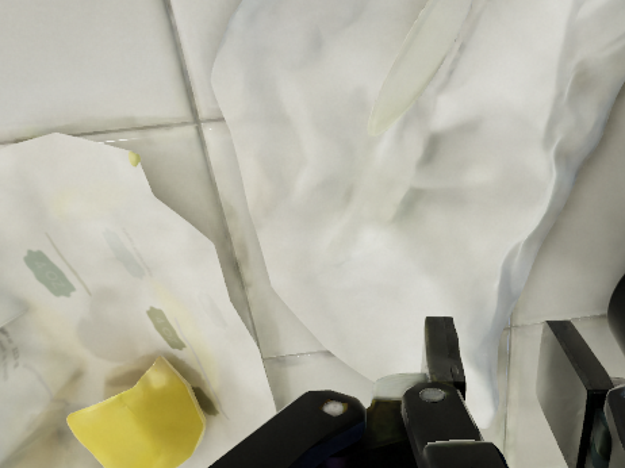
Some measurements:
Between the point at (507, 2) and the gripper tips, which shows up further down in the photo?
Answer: The gripper tips are further down in the photo.
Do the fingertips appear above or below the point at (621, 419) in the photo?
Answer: The fingertips appear above the point at (621, 419) in the photo.
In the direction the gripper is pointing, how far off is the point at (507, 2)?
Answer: 6.5 centimetres along the approach axis.
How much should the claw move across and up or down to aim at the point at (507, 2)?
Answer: Approximately 1.1 centimetres to the right and 8.6 centimetres up.
